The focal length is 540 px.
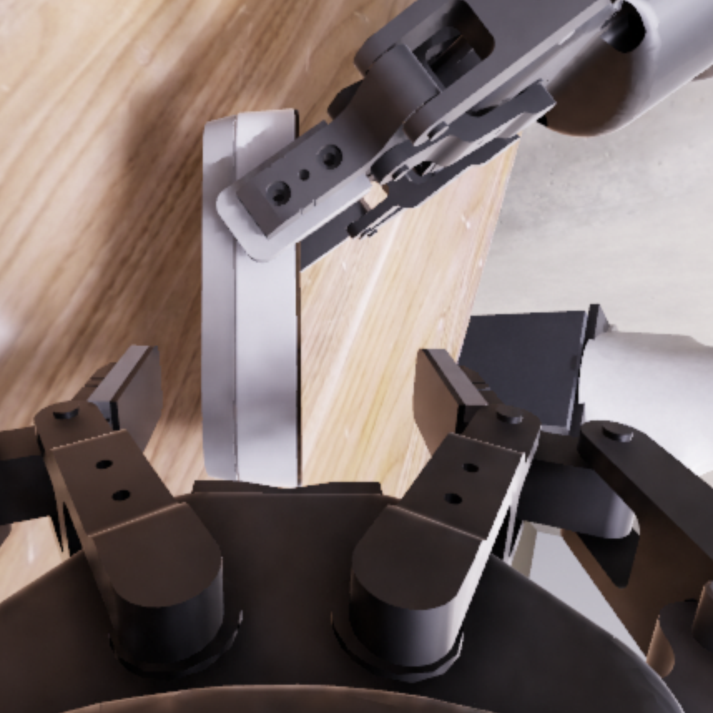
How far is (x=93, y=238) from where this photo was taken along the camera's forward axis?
0.175m

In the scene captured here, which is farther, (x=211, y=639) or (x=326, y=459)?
(x=326, y=459)

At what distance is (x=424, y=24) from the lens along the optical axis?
0.117 metres

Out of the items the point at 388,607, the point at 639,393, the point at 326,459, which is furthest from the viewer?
the point at 639,393

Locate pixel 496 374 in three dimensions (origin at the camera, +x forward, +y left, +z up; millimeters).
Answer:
(641, -151, -17)

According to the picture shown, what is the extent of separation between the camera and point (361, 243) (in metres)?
0.298

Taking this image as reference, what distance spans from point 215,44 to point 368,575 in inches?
9.04

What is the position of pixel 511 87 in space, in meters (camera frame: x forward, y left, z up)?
(0.150, -0.041, 0.075)

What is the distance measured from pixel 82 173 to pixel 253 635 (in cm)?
16.7

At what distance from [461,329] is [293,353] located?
0.264 metres

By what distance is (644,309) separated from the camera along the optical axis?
4.078 feet

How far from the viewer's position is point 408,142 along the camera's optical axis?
13.6 cm

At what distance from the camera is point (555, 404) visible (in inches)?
23.08

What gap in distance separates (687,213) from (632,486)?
1.072 m

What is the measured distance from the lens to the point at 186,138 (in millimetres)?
205

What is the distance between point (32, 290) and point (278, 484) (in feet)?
0.327

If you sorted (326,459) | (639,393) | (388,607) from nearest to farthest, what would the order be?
(388,607), (326,459), (639,393)

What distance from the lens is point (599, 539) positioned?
0.113 m

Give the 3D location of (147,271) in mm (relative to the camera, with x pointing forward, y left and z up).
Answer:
(192, 80, 33)

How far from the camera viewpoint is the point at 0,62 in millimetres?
149

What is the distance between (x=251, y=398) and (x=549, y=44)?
0.110 metres
